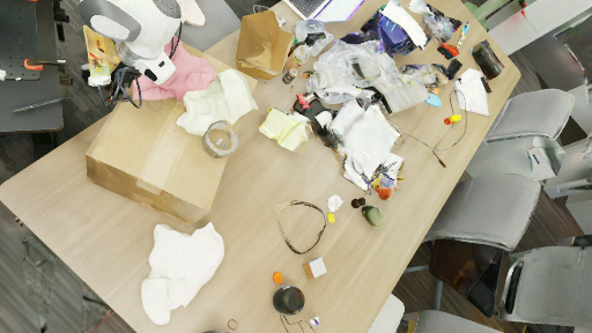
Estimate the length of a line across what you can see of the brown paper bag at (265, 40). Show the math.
Real span ~ 27.2 cm
Edges: (259, 78), (271, 10)
Span in pixels = sqrt((271 - 259)**2 + (78 - 10)**2) = 69 px
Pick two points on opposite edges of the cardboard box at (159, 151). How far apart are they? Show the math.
Real span ~ 34.0 cm
Edges: (103, 127), (220, 178)
Span in pixels = sqrt((220 - 103)**2 + (178 - 127)**2) = 128 px
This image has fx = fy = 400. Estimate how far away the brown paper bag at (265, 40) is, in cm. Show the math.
Distance from the camera = focal length * real span / span in pixels = 400 * 27.2 / 69 = 157.7 cm
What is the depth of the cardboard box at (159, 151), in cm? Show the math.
Distance from the camera = focal length * real span / span in pixels = 400 * 34.0 / 128 = 106.2 cm
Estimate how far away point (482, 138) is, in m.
2.150
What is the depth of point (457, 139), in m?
2.057
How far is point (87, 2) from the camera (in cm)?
73.5
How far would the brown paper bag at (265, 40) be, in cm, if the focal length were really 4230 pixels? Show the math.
Distance from the camera = focal length * real span / span in pixels = 4230 * 27.2 / 69 = 1667.5 cm
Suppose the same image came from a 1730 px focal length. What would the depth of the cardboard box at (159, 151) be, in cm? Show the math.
Distance from the camera = focal length * real span / span in pixels = 1730 * 34.0 / 128 = 459.5 cm
